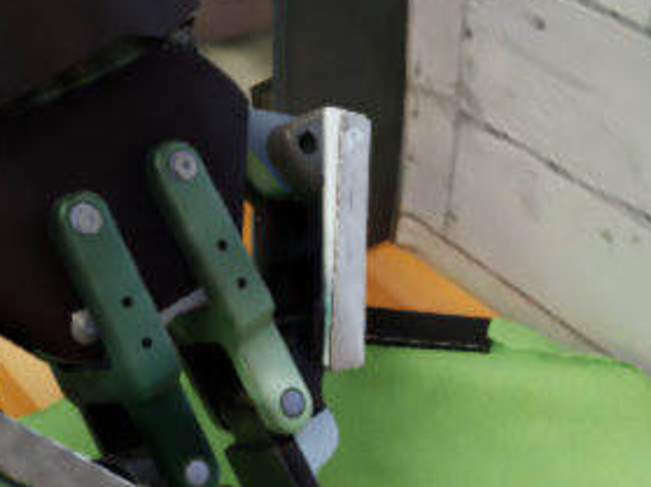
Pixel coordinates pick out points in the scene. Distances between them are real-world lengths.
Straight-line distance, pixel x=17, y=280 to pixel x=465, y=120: 19.7 cm.
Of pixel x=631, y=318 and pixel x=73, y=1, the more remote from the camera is pixel x=631, y=318.
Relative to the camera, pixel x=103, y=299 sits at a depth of 25.4 cm.
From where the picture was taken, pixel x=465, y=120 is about 41.4 cm away.
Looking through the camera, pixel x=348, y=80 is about 41.5 cm away.
